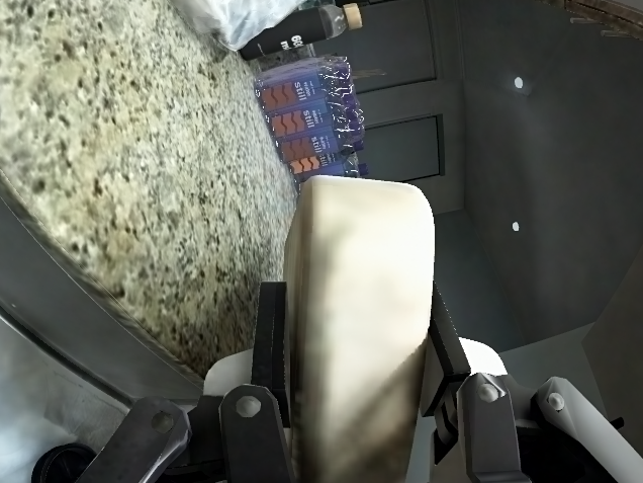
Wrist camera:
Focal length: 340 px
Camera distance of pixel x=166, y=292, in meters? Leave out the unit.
0.238

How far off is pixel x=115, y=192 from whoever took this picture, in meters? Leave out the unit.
0.198

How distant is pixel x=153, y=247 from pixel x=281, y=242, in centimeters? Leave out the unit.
38.1

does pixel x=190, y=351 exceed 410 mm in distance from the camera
No

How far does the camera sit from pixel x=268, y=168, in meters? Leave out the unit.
0.617

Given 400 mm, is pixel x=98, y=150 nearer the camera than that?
Yes

